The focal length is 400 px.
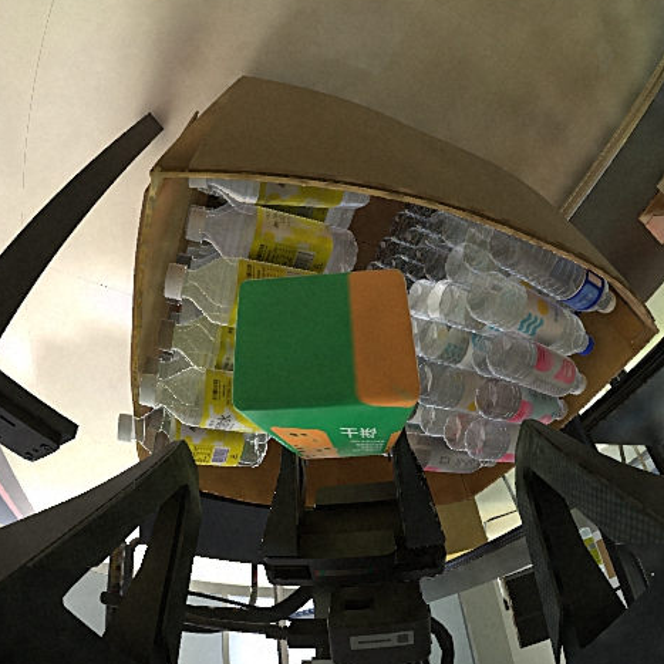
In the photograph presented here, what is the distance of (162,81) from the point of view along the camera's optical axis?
0.532 m

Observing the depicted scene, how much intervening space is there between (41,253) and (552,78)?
836 mm

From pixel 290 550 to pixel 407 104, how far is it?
66.9 centimetres

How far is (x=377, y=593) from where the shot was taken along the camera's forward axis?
0.525ft

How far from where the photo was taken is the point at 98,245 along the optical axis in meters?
0.742

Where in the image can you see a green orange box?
(349, 360)

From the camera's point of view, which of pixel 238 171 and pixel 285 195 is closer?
pixel 238 171

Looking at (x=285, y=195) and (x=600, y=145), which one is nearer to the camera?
(x=285, y=195)

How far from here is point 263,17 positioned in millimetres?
478

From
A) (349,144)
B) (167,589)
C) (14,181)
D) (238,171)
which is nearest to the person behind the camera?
(167,589)

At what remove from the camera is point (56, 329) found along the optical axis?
89.9cm

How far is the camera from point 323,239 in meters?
0.374

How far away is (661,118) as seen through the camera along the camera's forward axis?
0.523m

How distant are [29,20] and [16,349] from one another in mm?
902

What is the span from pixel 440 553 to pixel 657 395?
612mm

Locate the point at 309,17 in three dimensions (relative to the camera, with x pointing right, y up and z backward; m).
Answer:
(-0.041, 0.485, -0.485)

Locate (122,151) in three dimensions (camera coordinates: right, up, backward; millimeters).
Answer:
(-296, 243, -465)

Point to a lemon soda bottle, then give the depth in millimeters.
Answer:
(263, 231), 352 millimeters

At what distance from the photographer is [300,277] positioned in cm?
12.1
